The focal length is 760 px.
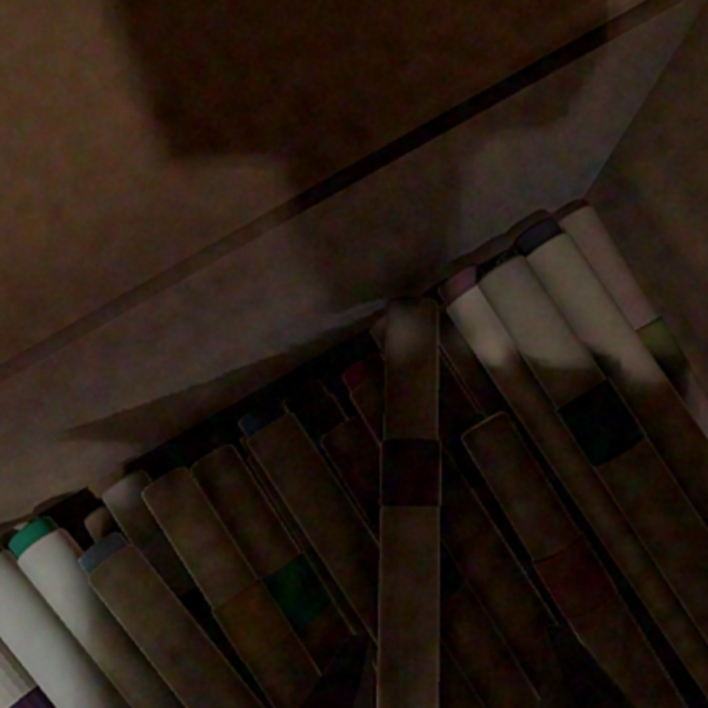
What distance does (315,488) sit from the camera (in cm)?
13.9

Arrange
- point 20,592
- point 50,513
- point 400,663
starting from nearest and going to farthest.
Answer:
point 400,663, point 20,592, point 50,513

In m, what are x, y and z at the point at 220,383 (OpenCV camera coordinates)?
(-0.025, 0.006, 0.144)

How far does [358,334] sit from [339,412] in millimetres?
20

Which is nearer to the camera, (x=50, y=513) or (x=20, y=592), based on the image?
(x=20, y=592)

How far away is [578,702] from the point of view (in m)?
0.08

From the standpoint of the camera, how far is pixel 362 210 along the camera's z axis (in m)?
0.09

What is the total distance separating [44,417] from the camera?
0.11m

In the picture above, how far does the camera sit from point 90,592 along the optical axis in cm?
14.8

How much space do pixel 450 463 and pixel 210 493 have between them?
0.05 metres

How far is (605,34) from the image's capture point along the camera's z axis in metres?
0.08

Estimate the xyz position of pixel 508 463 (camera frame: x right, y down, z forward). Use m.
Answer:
(0.028, 0.020, 0.133)

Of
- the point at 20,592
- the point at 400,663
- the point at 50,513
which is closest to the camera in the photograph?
the point at 400,663

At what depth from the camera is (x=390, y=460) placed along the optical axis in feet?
0.43

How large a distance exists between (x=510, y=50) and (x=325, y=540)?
92 mm

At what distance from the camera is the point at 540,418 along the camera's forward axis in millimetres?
133

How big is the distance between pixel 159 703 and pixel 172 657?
11 millimetres

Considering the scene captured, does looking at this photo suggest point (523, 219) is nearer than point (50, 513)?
Yes

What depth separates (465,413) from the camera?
0.14 metres

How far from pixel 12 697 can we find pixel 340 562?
0.07m

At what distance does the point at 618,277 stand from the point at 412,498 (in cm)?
5.9

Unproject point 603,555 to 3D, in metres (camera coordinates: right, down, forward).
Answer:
(0.047, 0.038, 0.137)
